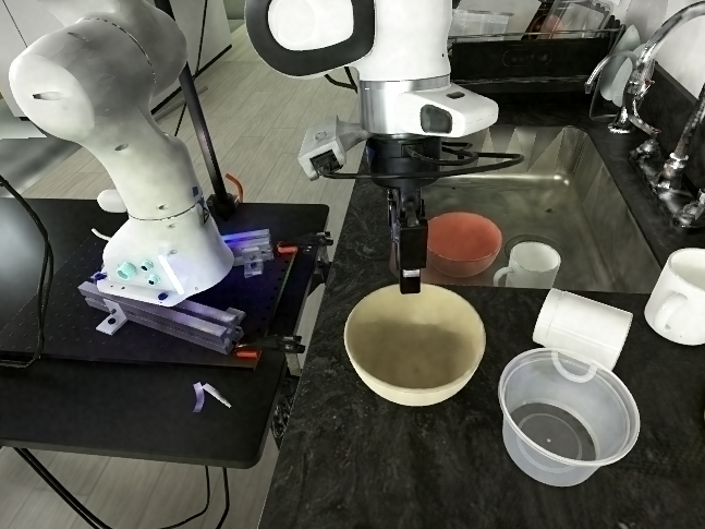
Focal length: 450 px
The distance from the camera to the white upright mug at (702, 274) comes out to 20.8 inches.
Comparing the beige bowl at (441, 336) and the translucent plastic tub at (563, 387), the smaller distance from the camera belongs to the translucent plastic tub.
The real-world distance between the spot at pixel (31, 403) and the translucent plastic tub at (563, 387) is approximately 28.8 inches.
